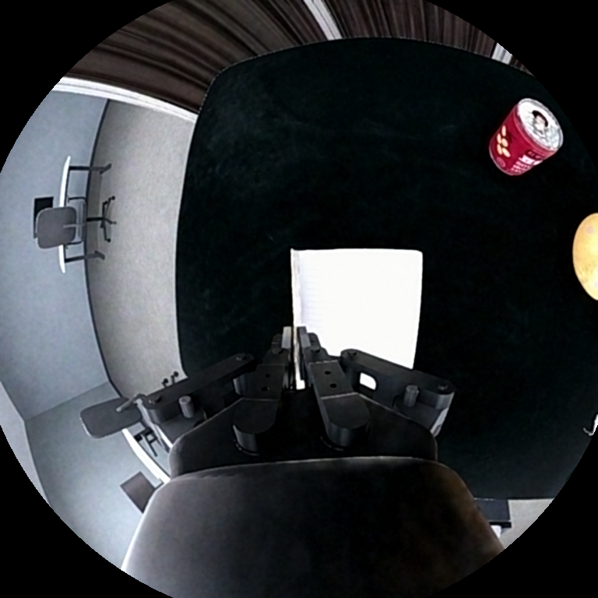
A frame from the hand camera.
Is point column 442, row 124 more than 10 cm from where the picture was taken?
yes
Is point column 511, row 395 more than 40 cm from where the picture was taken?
no
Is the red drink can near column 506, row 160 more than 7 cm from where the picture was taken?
yes
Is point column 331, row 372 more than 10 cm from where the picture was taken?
no
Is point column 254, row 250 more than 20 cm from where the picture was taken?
yes
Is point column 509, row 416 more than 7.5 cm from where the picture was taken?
yes
